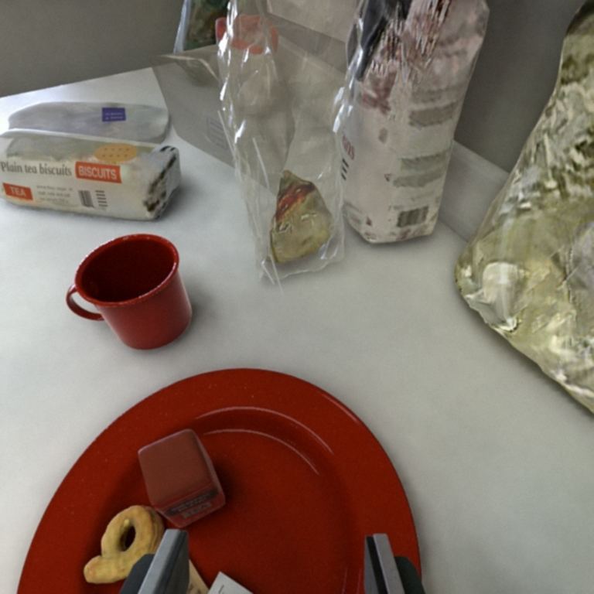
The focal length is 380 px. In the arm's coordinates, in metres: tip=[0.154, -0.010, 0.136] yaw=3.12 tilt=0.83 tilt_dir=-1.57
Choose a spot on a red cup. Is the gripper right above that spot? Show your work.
Red cup: pixel (145, 268)
Spot straight below the gripper: (292, 583)
Gap right in the image: about -0.155 m
Gap up in the image: about 0.263 m
Image right, in the arm's axes = (cos(yaw), sin(yaw)) = (cos(3.12), sin(3.12)) = (-1.000, 0.022)
Image up, in the arm's axes = (-sin(yaw), cos(yaw)) = (-0.022, -1.000)
Move = gap right * image right + gap up * image up = -0.155 * (-1.000, 0.022) + 0.263 * (-0.022, -1.000) = (0.149, -0.266) m
Target = tip + move = (0.154, -0.010) + (0.149, -0.266) = (0.303, -0.276) m
Distance to move = sqrt(0.149^2 + (-0.266)^2) = 0.305 m
Lined up (within 0.02 m)? 0.305 >= 0.02, so no
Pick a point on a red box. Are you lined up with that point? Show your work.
Red box: pixel (187, 469)
Spot straight below the gripper: (292, 583)
Gap right in the image: about -0.063 m
Gap up in the image: about 0.053 m
Image right, in the arm's axes = (cos(yaw), sin(yaw)) = (cos(3.12), sin(3.12)) = (-1.000, 0.022)
Image up, in the arm's axes = (-sin(yaw), cos(yaw)) = (-0.022, -1.000)
Move = gap right * image right + gap up * image up = -0.063 * (-1.000, 0.022) + 0.053 * (-0.022, -1.000) = (0.062, -0.054) m
Target = tip + move = (0.154, -0.010) + (0.062, -0.054) = (0.216, -0.064) m
Distance to move = sqrt(0.062^2 + (-0.054)^2) = 0.082 m
Lined up (within 0.02 m)? 0.082 >= 0.02, so no
